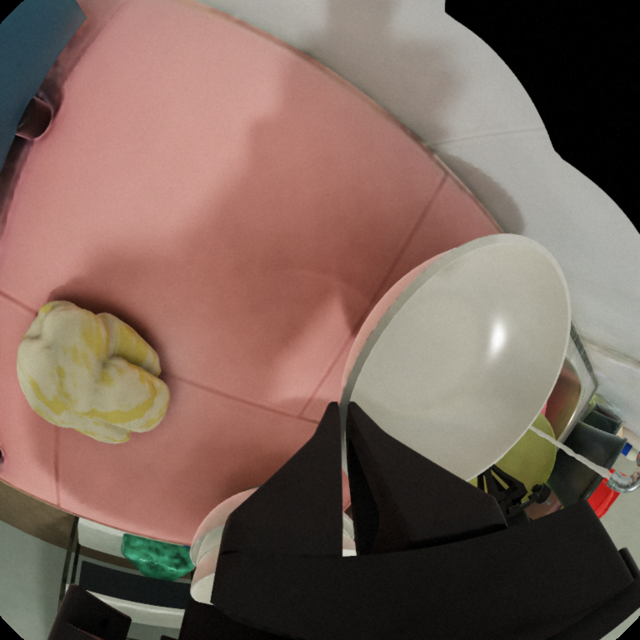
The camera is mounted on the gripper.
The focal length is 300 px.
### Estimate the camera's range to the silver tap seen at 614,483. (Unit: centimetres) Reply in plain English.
17.0 centimeters, roughly.

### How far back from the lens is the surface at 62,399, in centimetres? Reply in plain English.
Around 12.0 centimeters.

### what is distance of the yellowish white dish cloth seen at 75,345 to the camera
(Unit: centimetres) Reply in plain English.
Its depth is about 11.4 centimeters.

